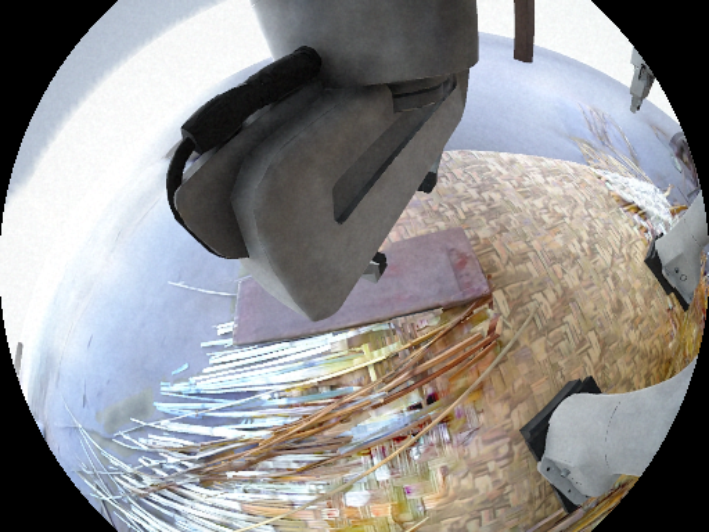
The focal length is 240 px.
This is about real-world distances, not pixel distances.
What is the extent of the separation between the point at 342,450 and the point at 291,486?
148 millimetres

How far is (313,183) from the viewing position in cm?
6.1

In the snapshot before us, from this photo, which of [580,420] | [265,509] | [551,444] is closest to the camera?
[580,420]

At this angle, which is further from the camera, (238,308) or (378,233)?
(238,308)

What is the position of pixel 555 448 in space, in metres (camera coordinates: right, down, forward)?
(0.301, 0.272, 0.202)

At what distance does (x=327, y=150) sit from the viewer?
0.196 ft

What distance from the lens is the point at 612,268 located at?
382mm

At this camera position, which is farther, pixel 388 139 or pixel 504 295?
pixel 504 295

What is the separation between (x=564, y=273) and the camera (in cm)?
42.2

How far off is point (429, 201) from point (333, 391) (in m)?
0.509

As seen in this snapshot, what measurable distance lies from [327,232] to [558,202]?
768mm

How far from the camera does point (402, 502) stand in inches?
11.06

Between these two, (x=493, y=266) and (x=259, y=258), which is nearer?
(x=259, y=258)

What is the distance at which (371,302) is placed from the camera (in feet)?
1.552

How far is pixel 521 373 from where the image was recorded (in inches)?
13.86

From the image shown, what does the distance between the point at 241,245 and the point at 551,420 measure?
0.469m

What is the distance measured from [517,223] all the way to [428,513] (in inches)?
26.05

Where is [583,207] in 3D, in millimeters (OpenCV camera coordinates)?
(690, -177, 493)

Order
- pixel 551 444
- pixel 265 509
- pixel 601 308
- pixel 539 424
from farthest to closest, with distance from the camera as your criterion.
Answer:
1. pixel 601 308
2. pixel 265 509
3. pixel 539 424
4. pixel 551 444

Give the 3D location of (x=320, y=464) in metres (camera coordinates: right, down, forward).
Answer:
(-0.059, 0.344, 0.323)

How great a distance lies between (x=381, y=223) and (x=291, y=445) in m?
0.452

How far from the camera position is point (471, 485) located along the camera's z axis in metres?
0.267

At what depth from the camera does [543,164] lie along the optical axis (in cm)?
61.1
